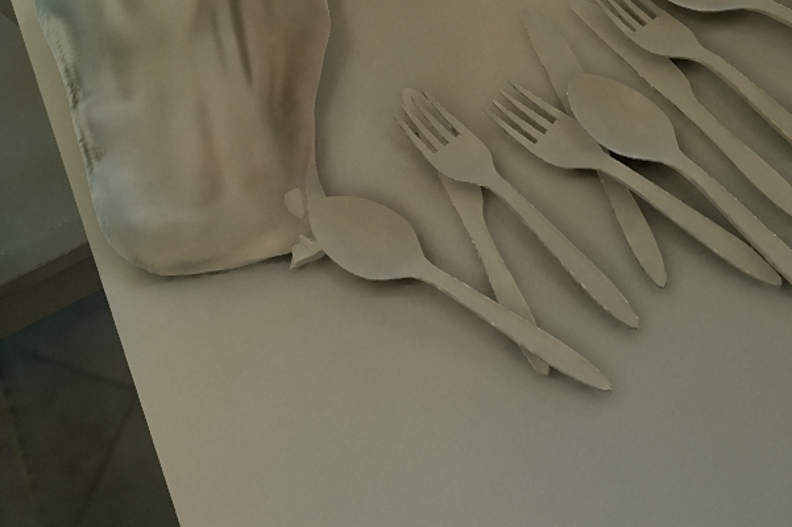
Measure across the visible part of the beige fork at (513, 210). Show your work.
True size ≈ 12.0 cm
Edges: (446, 143), (632, 329)
Size in the image = √((632 - 446)² + (329 - 143)²) = 263 px
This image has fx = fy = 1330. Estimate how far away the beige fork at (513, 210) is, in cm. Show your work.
Depth = focal length · true size / size in the image = 1330 · 12.0 / 263 = 60.7 cm
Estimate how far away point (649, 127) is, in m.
0.593
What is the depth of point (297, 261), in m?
0.597
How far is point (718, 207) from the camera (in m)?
0.556
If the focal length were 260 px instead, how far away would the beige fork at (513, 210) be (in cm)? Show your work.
Depth = focal length · true size / size in the image = 260 · 12.0 / 263 = 11.9 cm
